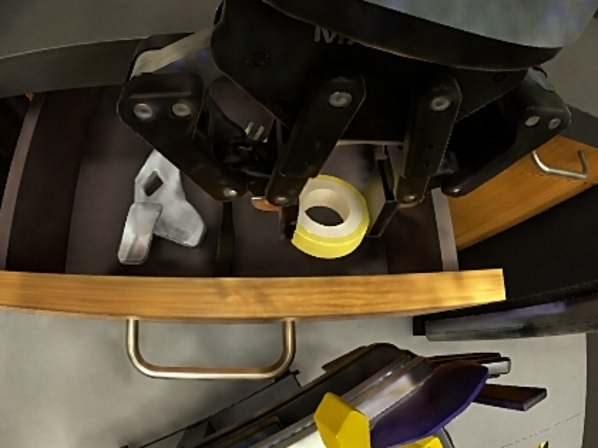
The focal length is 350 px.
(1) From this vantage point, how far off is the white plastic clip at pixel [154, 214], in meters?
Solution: 0.239 meters
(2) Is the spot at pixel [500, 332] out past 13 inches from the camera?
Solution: yep
